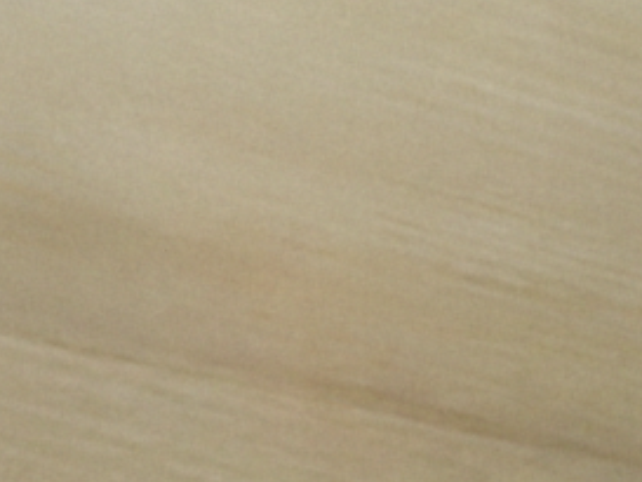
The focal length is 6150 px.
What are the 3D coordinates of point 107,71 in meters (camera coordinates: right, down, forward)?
(-0.037, -0.029, 1.063)

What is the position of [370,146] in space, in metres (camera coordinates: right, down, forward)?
(0.009, -0.016, 1.073)

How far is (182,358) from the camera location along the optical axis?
3.427 feet

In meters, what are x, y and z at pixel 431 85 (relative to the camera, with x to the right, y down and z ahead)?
(0.019, -0.027, 1.082)

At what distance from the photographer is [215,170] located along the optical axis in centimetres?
106.2

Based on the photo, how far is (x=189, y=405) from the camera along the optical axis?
40.99 inches

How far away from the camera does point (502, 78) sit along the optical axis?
108.7cm

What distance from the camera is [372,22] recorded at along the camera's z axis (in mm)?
1083

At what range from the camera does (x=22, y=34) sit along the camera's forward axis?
1.061 m

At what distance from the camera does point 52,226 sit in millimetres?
1048

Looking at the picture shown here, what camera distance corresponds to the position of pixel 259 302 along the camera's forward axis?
1053 millimetres

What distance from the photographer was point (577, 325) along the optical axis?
1070mm
